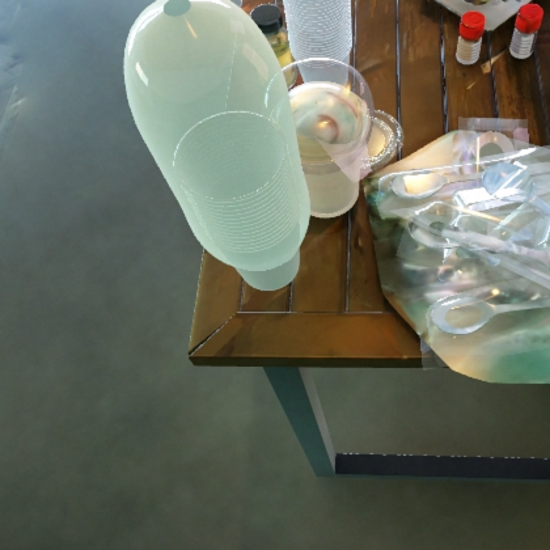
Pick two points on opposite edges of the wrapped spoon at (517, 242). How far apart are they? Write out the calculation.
Actual size ≈ 4.9 cm
Edge pixels: (512, 263), (525, 211)
Size in pixels = √((525 − 512)² + (263 − 211)²) = 54 px
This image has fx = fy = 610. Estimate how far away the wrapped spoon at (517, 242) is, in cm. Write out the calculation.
Distance from the camera = focal length × actual size ÷ size in pixels = 610 × 4.9 ÷ 54 = 55.4 cm
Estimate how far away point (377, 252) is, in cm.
57.6
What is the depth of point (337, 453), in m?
1.21
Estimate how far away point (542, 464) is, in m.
1.17
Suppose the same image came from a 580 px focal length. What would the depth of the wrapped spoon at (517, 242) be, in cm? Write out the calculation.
Distance from the camera = focal length × actual size ÷ size in pixels = 580 × 4.9 ÷ 54 = 52.6 cm
